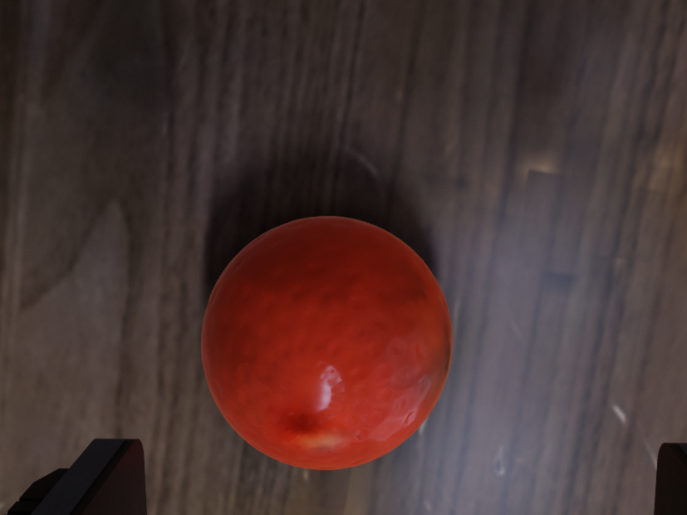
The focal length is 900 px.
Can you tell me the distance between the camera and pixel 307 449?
190mm

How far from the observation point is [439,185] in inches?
9.15

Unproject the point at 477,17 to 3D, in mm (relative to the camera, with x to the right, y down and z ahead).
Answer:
(33, -60, 224)

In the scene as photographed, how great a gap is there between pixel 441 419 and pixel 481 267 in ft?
0.144

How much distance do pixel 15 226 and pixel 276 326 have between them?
3.65 inches

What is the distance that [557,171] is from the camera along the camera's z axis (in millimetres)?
230

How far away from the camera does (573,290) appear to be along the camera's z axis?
9.31 inches

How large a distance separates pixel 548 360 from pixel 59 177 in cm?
13.8

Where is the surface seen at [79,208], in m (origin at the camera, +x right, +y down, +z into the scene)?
(-0.069, -0.013, 0.237)

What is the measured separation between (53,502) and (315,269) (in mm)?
83

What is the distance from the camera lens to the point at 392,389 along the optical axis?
18.8cm

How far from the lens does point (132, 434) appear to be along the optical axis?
0.249 meters

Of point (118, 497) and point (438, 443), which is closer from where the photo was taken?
point (118, 497)

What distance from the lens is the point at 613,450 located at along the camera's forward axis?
0.245 m

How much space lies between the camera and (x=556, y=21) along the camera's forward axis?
22.3cm

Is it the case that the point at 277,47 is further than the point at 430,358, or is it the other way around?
the point at 277,47

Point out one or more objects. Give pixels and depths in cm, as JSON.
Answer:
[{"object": "round fruit", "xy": [333, 385], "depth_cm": 18.1}]

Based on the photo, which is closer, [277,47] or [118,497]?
[118,497]
